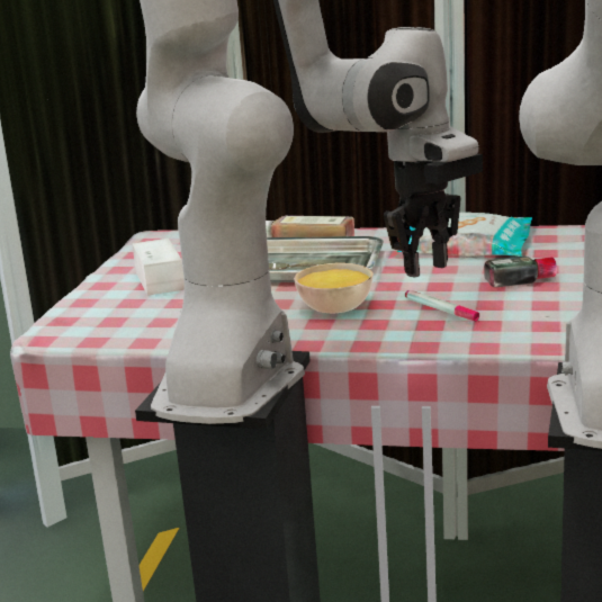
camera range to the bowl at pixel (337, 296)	5.3 ft
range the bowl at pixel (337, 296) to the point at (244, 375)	1.0 ft
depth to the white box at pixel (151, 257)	5.9 ft
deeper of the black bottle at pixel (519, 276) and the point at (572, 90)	the black bottle at pixel (519, 276)
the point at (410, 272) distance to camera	5.2 ft
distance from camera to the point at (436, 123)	5.0 ft
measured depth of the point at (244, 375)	4.3 ft
